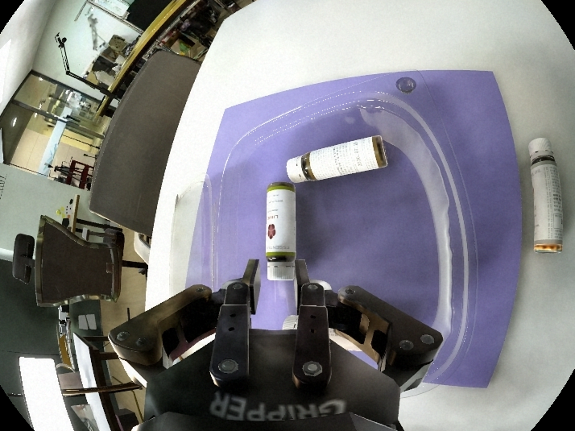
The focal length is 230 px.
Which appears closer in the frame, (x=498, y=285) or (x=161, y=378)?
(x=161, y=378)

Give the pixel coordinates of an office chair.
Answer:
(72, 255)

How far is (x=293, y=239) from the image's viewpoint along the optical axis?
17.8cm

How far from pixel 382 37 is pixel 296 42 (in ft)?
0.401

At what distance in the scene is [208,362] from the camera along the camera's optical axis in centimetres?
6.5

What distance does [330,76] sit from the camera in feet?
0.695

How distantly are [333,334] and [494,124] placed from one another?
0.654 ft

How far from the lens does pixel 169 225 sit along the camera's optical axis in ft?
1.024

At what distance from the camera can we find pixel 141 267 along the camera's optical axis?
4.854 ft

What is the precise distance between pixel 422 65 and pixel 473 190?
12.9cm

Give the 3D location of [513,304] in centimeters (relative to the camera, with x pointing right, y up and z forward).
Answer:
(15.3, -6.1, 9.3)

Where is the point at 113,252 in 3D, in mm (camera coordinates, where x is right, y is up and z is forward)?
(-1043, -230, 1086)

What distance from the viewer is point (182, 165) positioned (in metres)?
0.326

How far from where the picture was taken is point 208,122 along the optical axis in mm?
313

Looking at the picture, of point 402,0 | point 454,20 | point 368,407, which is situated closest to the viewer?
point 368,407

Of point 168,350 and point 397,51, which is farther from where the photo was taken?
point 397,51

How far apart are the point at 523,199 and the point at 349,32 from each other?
0.257 m

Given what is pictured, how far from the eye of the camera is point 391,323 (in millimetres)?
81

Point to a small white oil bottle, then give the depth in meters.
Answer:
(538, 171), 0.085 meters
